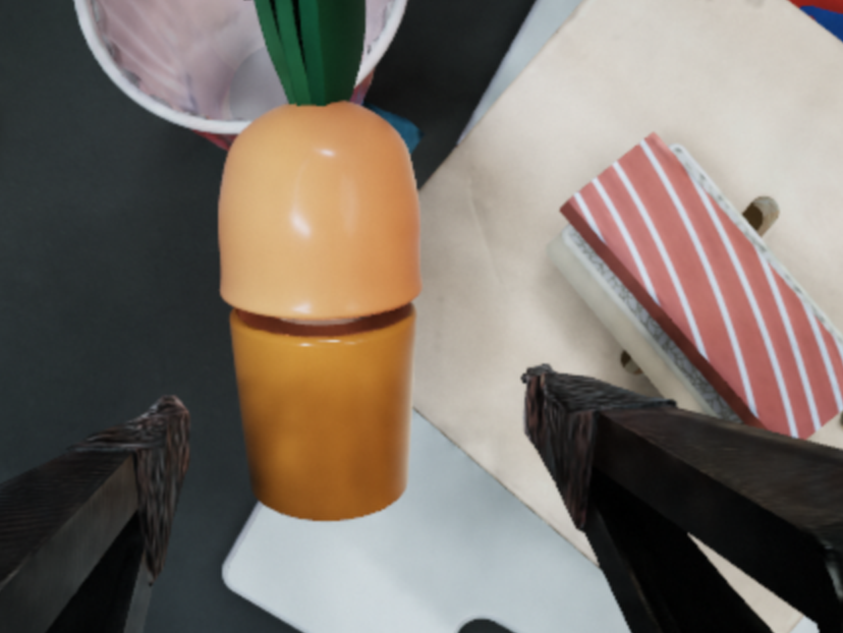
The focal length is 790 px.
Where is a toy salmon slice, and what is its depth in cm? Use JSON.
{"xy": [728, 348], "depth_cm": 17.7}
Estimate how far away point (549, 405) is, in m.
0.13
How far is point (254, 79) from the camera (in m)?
0.34
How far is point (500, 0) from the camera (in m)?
0.33
